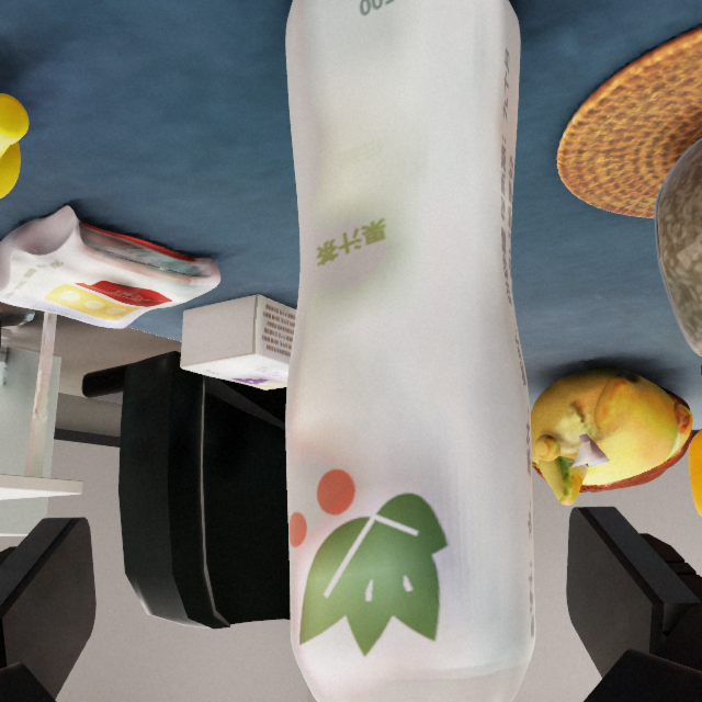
how far away is the white bottle at (387, 452) from the camera in this shot
In m, please. A rough figure will do. Format: JSON Answer: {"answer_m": 0.17}
From where this photo was taken, how far away is the spot at (65, 151) (m)? A rough figure will do. Format: JSON Answer: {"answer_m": 0.32}
Depth-wise, which is further back, the spot at (576, 357) or the spot at (251, 53)? Format: JSON Answer: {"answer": "spot at (576, 357)"}
Report the depth value at the spot at (52, 595). In m, please. A rough figure will do. Format: JSON Answer: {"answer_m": 0.12}
From where this photo was taken, how far away is the spot at (383, 614) (m)? A rough figure will do. Format: JSON Answer: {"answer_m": 0.17}
Not the pixel distance, the real one: how far is the spot at (52, 595) from the white bottle at (387, 452) (m)? A rough figure will do. Format: JSON Answer: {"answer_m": 0.08}
